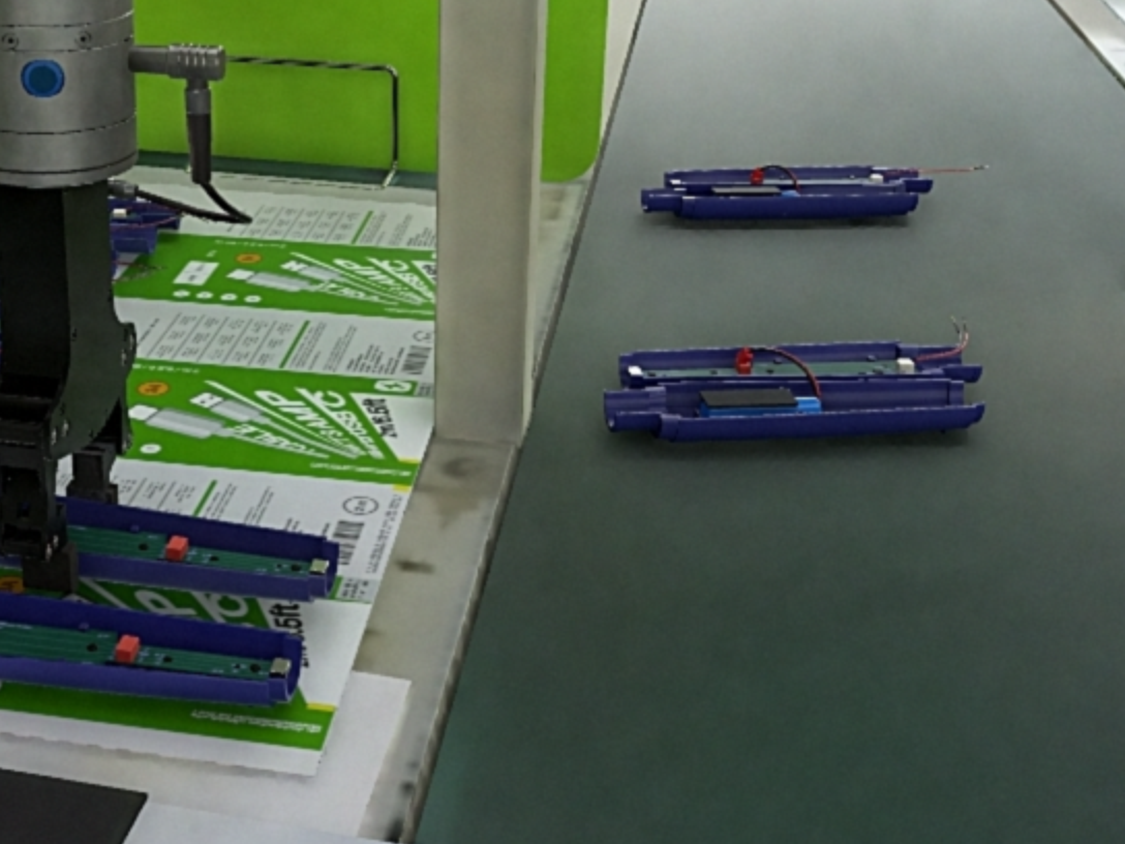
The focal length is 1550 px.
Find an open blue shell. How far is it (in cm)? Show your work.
Position in the image: (842, 416)
Opposite edges: (603, 398), (963, 387)
Apparent size = √((963 - 603)² + (398 - 387)²) = 360 px
Real size ≈ 16.8 cm
Depth = focal length · real size / apparent size = 1550 · 16.8 / 360 = 72.3 cm
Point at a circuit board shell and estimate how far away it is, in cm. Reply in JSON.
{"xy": [263, 571], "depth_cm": 55.2}
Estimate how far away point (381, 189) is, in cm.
102.1
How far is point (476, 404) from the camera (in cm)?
68.8
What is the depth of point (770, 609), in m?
0.579
